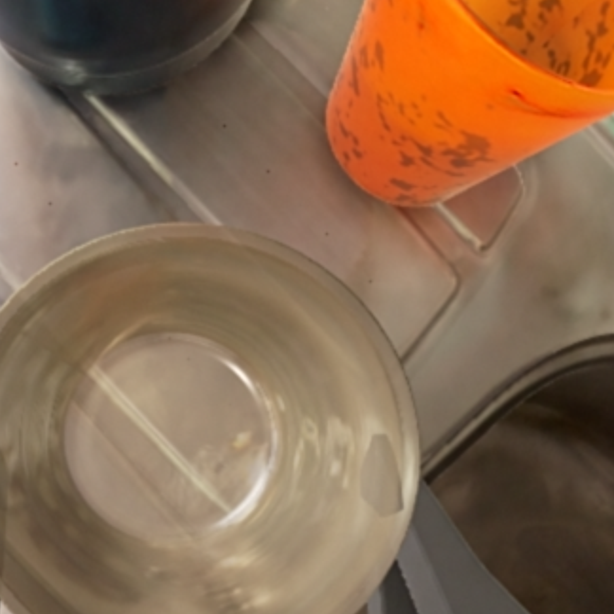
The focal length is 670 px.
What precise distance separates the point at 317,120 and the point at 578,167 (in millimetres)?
116

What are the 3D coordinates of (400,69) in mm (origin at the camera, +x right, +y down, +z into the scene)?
(26, -61, 165)

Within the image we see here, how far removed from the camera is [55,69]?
0.694 feet

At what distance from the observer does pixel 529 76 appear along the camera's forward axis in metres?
0.134

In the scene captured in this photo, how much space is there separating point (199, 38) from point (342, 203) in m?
0.079

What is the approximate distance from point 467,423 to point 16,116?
207mm

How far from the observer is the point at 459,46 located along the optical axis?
139 mm

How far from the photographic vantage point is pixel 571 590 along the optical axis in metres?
0.394

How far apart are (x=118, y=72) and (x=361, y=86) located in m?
0.085

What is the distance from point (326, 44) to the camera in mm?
252

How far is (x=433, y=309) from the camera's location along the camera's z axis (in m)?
0.246

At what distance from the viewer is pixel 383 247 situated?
0.805 feet

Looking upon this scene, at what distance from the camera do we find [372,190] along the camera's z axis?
236 millimetres

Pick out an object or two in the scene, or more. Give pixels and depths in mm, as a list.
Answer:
- translucent cup (198, 425): 198 mm
- orange cup (497, 14): 212 mm

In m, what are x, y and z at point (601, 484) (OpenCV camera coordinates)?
(0.191, 0.115, 0.394)
